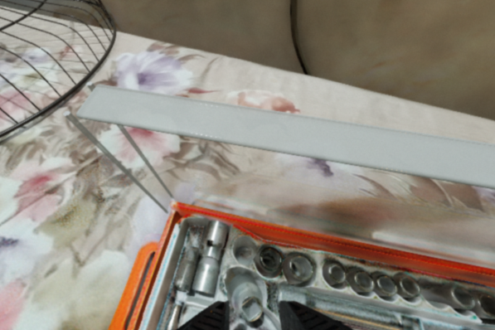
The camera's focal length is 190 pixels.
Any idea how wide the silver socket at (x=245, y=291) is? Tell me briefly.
Looks like 0.7 in.
